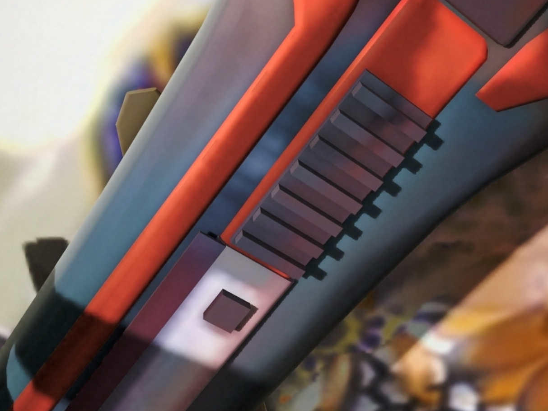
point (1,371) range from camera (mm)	92
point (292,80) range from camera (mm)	69
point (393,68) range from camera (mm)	69
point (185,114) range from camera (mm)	72
